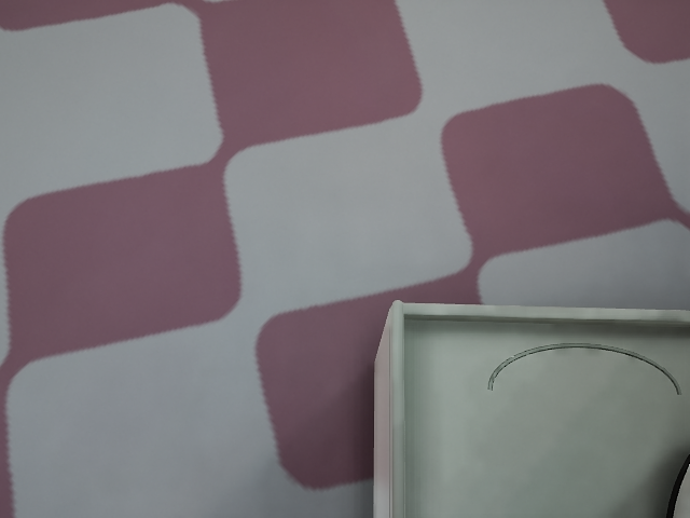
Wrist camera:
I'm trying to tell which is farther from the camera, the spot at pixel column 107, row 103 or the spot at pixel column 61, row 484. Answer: The spot at pixel column 107, row 103
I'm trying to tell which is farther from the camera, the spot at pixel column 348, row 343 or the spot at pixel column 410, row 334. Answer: The spot at pixel column 348, row 343
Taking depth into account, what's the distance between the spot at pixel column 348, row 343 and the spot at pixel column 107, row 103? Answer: 142mm
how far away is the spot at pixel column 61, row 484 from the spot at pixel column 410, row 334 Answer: 138mm
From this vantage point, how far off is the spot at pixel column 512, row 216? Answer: 297mm
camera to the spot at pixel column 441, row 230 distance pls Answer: 294mm
